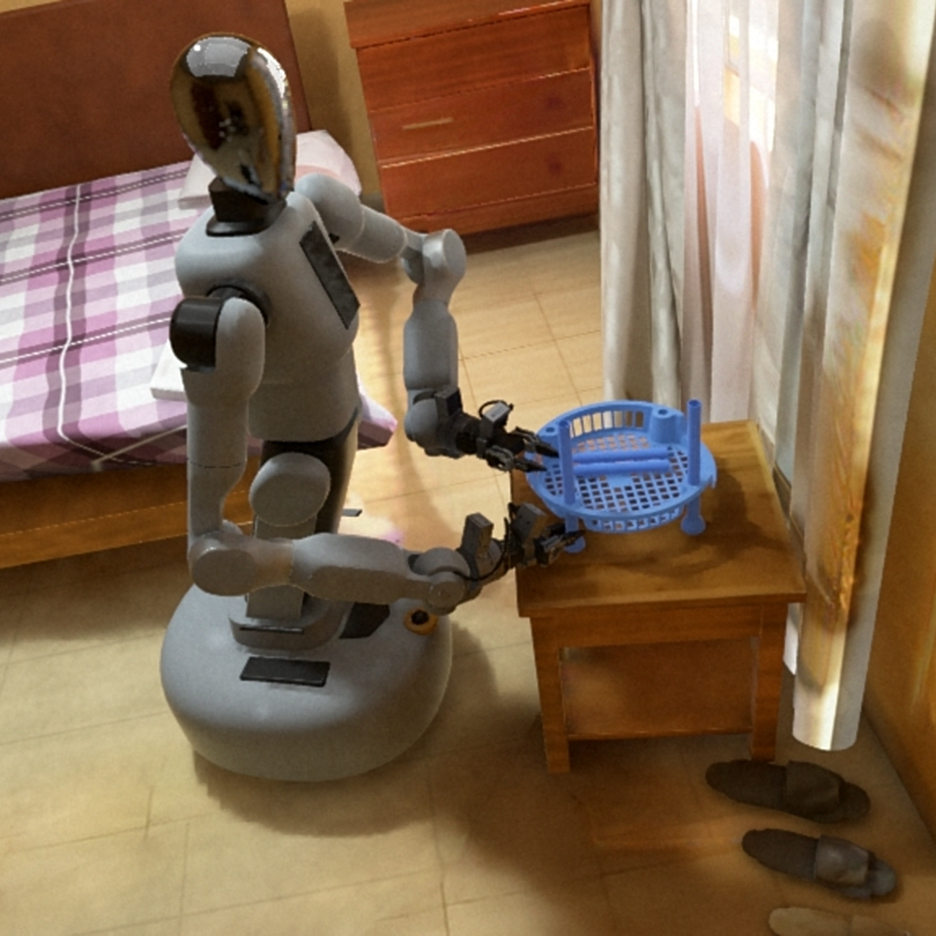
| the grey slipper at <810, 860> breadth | 0.08 meters |
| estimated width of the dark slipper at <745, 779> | 0.10 meters |
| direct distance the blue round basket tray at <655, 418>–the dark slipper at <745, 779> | 0.69 meters |
